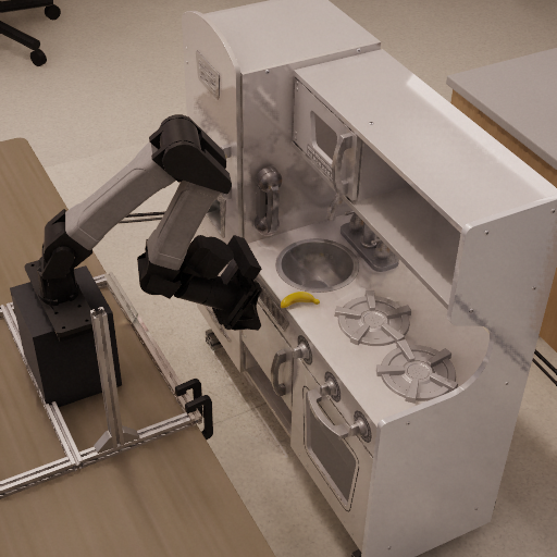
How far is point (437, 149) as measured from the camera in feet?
5.012

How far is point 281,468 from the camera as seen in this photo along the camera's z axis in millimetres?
2078

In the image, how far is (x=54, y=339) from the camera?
1640 mm

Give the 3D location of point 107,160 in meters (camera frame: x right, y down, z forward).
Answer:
(-0.521, -0.359, 2.964)

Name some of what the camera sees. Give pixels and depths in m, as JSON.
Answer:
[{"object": "gray basin", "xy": [323, 258], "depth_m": 1.932}, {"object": "yellow banana", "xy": [300, 298], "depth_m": 1.774}, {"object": "white cabinet door", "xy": [279, 351], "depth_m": 1.848}, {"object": "oven door", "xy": [347, 460], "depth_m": 1.751}, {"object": "microwave door", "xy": [342, 155], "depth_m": 1.610}, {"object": "gray handset", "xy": [268, 174], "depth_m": 1.799}]

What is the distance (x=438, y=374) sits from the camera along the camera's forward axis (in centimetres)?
165.0

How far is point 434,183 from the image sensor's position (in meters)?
1.457

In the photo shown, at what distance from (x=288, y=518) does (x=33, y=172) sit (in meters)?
1.003

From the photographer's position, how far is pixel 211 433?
5.812 ft

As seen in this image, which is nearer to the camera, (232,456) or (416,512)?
(416,512)

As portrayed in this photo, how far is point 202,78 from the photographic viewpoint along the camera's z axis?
1816 millimetres

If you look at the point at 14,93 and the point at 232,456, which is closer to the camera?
the point at 232,456

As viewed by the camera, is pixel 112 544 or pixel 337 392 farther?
pixel 337 392

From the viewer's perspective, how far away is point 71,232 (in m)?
1.560

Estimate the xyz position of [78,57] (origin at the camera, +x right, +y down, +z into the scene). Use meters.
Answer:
(-0.710, -0.787, 3.462)

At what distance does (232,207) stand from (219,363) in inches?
21.67

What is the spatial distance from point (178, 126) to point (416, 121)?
15.27 inches

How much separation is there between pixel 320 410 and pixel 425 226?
37.8cm
